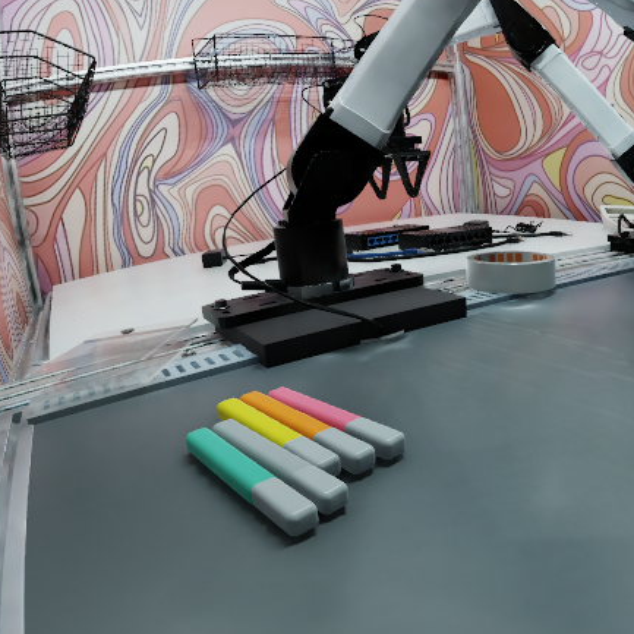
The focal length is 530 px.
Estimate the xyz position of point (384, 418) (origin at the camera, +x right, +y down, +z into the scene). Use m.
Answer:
(0.035, 0.051, 0.268)

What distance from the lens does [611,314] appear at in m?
0.41

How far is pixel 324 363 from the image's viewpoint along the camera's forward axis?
14.16 inches

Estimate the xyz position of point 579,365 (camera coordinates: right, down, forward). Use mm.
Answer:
(166, 26, 308)

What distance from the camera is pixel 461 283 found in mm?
565

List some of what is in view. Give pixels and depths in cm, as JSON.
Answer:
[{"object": "yellow highlighter", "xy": [239, 412], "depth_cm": 26.5}]

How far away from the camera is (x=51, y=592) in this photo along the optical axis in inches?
6.04

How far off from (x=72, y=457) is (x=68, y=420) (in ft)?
0.19

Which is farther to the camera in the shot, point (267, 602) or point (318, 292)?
point (318, 292)

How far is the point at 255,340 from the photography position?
37.3 centimetres

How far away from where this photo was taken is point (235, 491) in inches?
8.41

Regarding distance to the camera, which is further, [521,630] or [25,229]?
[25,229]

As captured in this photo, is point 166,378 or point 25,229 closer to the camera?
point 166,378

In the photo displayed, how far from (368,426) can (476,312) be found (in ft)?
0.82

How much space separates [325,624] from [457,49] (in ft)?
5.28

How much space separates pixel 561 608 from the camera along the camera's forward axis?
12.8cm

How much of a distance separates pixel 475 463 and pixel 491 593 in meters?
0.08

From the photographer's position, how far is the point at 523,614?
0.423ft
